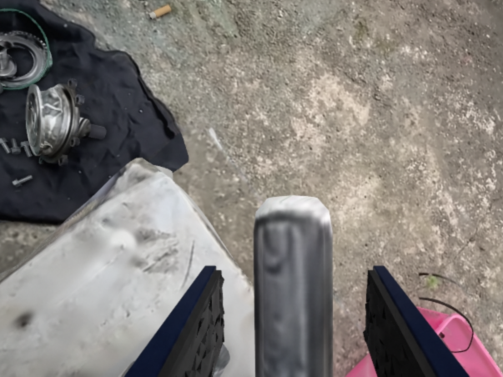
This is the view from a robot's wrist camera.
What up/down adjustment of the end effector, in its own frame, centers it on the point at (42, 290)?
0.115 metres down.
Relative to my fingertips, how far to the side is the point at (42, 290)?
0.268 metres to the left.
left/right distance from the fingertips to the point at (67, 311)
0.243 metres to the left.
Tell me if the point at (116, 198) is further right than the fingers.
No.
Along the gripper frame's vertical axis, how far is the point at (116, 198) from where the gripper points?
0.027 metres down.
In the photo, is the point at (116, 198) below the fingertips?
No.
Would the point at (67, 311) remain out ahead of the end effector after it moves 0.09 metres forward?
Yes.
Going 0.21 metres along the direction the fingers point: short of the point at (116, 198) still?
Yes.
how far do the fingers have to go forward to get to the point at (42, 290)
About 0.216 metres.
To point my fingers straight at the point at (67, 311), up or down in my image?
Down.
